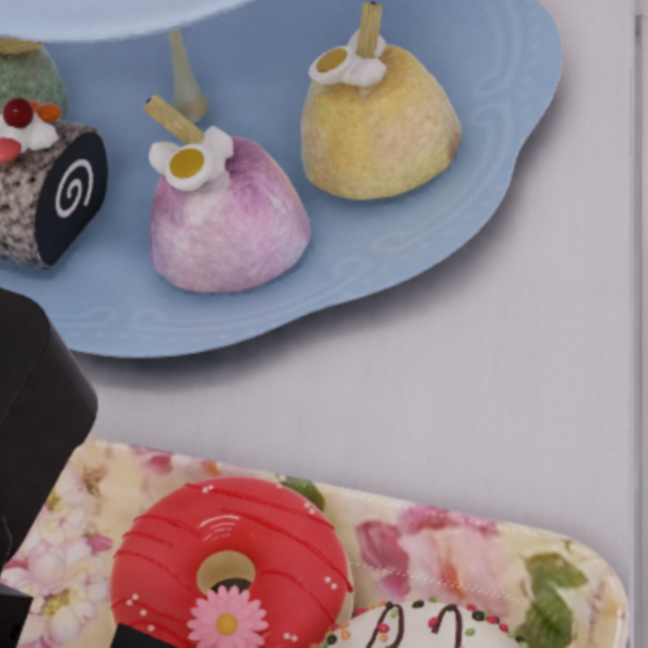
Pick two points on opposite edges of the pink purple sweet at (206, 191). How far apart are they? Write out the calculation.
Actual size ≈ 4.7 cm
Endpoints: (153, 194), (294, 188)
Size in pixels = √((294 - 153)² + (194 - 188)²) = 141 px
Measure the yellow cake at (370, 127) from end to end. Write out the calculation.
Actual size ≈ 5.5 cm
Endpoints: (320, 57), (414, 189)
Size in pixels = √((414 - 320)² + (189 - 57)²) = 162 px
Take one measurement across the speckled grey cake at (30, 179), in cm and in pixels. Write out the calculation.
Actual size ≈ 5.6 cm
Endpoints: (10, 262), (50, 103)
Size in pixels = √((50 - 10)² + (262 - 103)²) = 164 px
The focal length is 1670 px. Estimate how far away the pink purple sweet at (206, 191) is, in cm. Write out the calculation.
Distance = focal length × actual size / size in pixels = 1670 × 4.7 / 141 = 55.7 cm
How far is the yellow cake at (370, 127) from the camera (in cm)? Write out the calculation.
Distance = focal length × actual size / size in pixels = 1670 × 5.5 / 162 = 56.7 cm
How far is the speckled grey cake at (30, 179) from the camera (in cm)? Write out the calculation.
Distance = focal length × actual size / size in pixels = 1670 × 5.6 / 164 = 57.0 cm
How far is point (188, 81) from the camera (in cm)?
60.8
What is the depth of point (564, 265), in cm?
54.6
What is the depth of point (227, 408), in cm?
52.9
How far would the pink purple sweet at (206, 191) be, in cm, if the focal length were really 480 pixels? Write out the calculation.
Distance = focal length × actual size / size in pixels = 480 × 4.7 / 141 = 16.0 cm
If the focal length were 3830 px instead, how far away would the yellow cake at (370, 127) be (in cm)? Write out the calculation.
Distance = focal length × actual size / size in pixels = 3830 × 5.5 / 162 = 130.0 cm
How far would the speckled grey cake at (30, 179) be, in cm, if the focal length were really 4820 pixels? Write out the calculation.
Distance = focal length × actual size / size in pixels = 4820 × 5.6 / 164 = 164.6 cm
